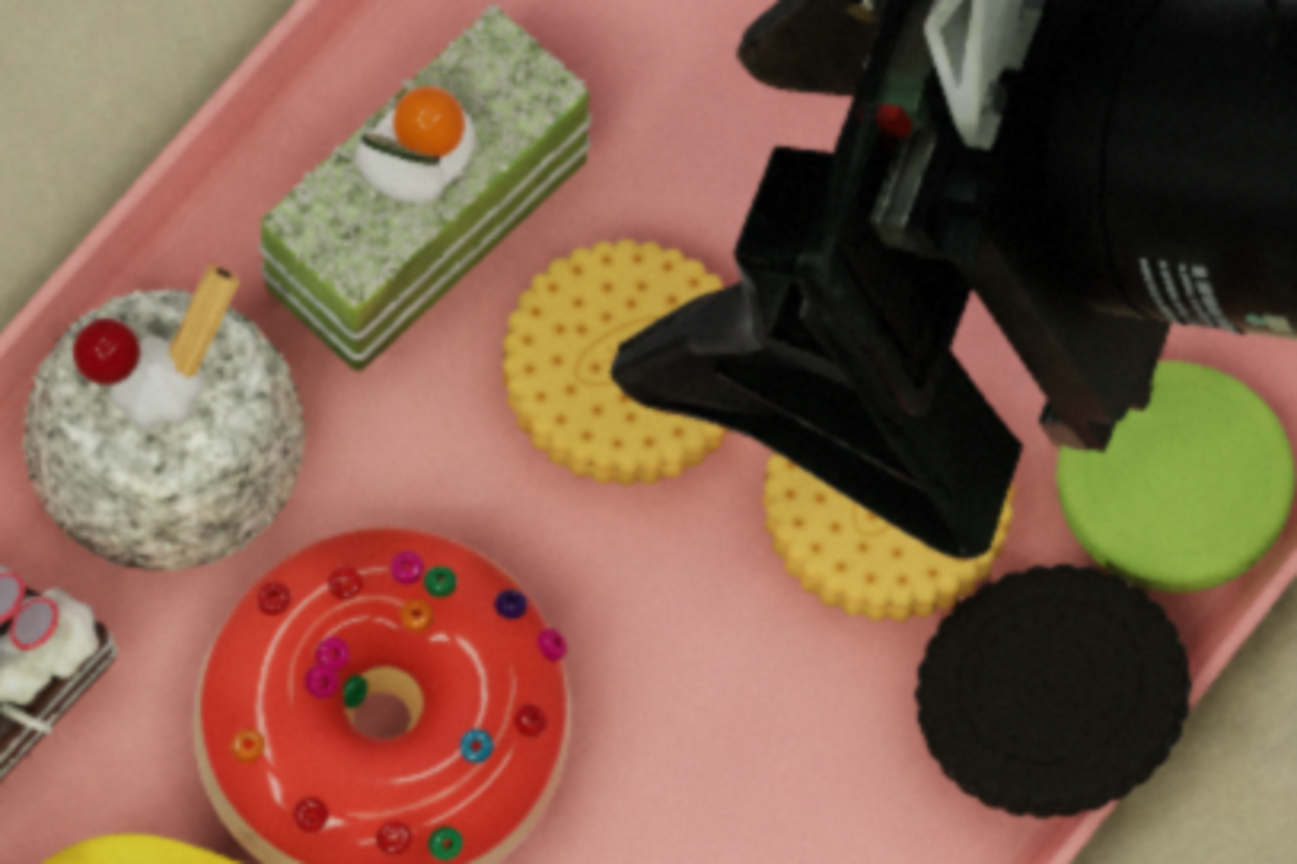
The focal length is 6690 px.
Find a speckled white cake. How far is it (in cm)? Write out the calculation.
Pixel: (202, 473)
Edge pixels: (117, 296), (206, 563)
Span in the image = √((206 − 117)² + (563 − 296)²) = 281 px
Physical span ≈ 5.3 cm
Depth = focal length × physical span ÷ span in the image = 6690 × 5.3 ÷ 281 = 126.2 cm
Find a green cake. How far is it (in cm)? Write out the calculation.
Pixel: (476, 132)
Edge pixels: (293, 315), (557, 60)
Span in the image = √((557 − 293)² + (315 − 60)²) = 367 px
Physical span ≈ 7.0 cm
Depth = focal length × physical span ÷ span in the image = 6690 × 7.0 ÷ 367 = 127.6 cm
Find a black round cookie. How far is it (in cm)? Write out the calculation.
Pixel: (1050, 728)
Edge pixels: (914, 691), (1191, 691)
Span in the image = 1191 − 914 = 277 px
Physical span ≈ 5.2 cm
Depth = focal length × physical span ÷ span in the image = 6690 × 5.2 ÷ 277 = 125.6 cm
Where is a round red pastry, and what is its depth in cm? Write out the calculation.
Pixel: (253, 722)
Edge pixels: (194, 714), (569, 714)
Span in the image = 569 − 194 = 375 px
Physical span ≈ 6.9 cm
Depth = focal length × physical span ÷ span in the image = 6690 × 6.9 ÷ 375 = 123.1 cm
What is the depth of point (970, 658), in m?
1.250
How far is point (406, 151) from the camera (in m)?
1.245
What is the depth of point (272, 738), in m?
1.218
